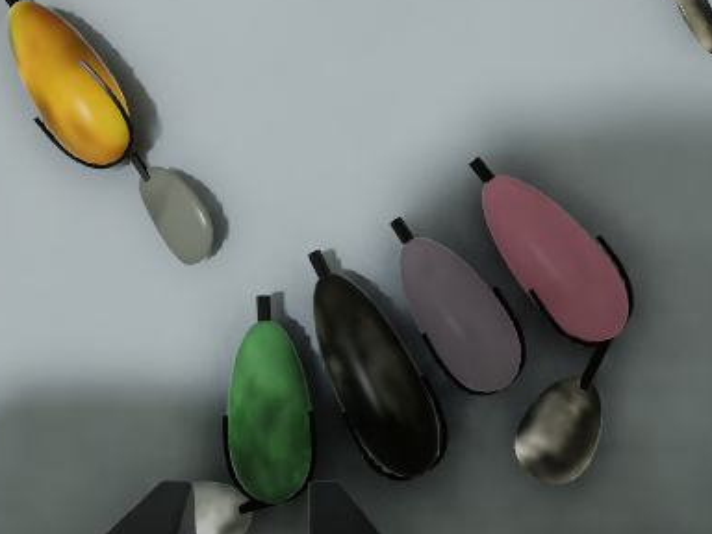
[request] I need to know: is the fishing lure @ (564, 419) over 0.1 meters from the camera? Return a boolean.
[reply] True
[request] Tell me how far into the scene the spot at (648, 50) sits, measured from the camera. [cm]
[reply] 15.6 centimeters
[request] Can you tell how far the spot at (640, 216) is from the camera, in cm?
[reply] 15.3 centimeters
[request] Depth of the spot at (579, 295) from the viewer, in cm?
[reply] 14.0 centimeters
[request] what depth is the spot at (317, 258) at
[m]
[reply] 0.144 meters
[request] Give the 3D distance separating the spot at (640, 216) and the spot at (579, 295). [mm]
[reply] 22 millimeters
